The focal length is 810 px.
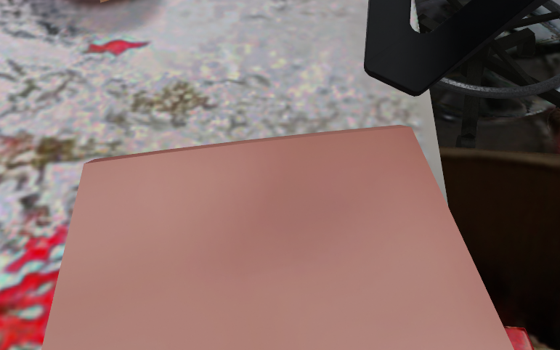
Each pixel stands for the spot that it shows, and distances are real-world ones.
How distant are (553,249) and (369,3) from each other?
870mm

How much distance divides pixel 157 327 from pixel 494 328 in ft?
0.16

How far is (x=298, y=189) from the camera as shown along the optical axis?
5.20 inches

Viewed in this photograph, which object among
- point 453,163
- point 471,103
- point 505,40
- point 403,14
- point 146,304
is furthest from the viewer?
point 505,40

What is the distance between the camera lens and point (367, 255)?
12.5cm

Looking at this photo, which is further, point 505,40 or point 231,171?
point 505,40

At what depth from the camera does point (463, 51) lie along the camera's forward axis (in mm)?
193

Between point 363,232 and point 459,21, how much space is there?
8.7cm

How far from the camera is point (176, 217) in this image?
0.13m

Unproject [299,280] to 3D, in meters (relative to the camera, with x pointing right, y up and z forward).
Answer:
(0.003, -0.016, 0.123)

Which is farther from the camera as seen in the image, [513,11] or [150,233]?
[513,11]

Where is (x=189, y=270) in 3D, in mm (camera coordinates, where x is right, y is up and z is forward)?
(-14, -15, 125)

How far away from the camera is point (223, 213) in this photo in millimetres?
130

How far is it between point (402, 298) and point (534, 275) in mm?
971

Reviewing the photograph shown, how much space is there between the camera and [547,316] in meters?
1.09

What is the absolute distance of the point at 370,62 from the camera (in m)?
0.19

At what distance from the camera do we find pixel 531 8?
0.20 metres
